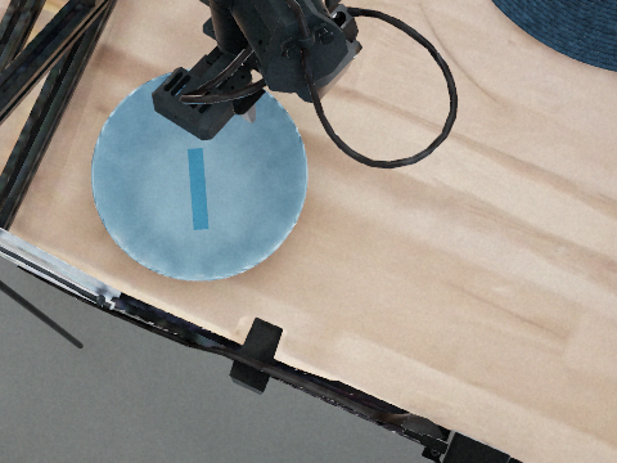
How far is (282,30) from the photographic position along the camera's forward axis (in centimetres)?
100.5

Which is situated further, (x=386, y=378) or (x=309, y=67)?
(x=386, y=378)

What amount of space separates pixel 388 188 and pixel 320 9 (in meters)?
0.29

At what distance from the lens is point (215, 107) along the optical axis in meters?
1.13

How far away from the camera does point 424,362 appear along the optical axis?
4.166 ft

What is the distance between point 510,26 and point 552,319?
0.818ft

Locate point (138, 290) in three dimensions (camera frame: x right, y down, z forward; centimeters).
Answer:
(-13.9, 4.8, 127.0)

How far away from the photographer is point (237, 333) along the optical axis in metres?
1.27

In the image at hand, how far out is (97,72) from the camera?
1.30 meters

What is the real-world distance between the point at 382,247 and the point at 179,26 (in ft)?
0.83

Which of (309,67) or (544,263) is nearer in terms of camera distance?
(309,67)

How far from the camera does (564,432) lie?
4.149ft

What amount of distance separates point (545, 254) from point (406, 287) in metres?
0.12

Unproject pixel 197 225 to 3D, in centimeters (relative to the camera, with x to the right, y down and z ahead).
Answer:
(-9.1, -0.5, 127.8)

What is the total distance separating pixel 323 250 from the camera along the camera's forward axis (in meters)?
1.28

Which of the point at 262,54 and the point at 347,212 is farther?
the point at 347,212

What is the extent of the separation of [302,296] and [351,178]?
0.11 meters

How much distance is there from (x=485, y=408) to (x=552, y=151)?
0.726 feet

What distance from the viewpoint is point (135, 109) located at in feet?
4.11

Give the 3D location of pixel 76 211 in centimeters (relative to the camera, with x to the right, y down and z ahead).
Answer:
(-19.1, -1.6, 127.9)

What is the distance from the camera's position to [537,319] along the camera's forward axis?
50.36 inches
